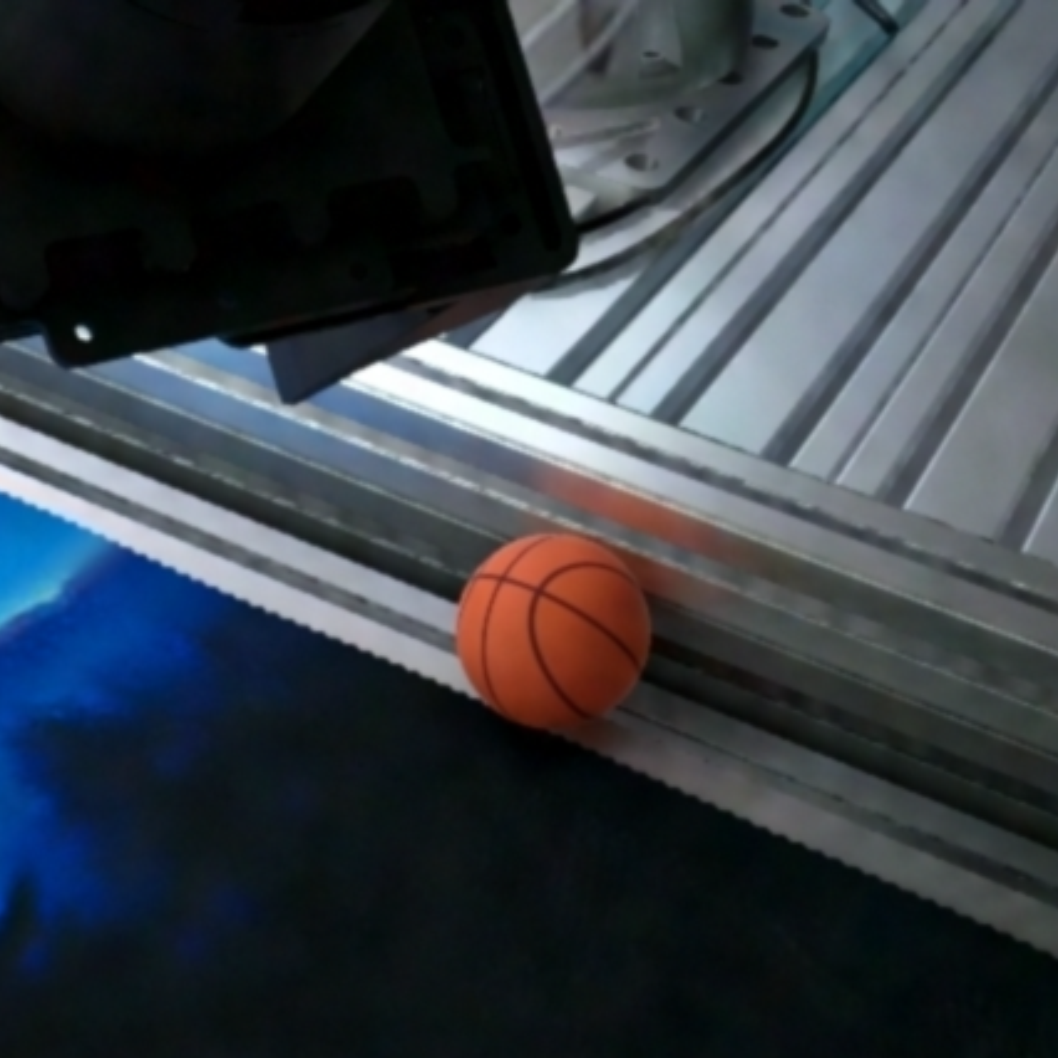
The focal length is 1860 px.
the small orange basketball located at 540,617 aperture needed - 61 mm
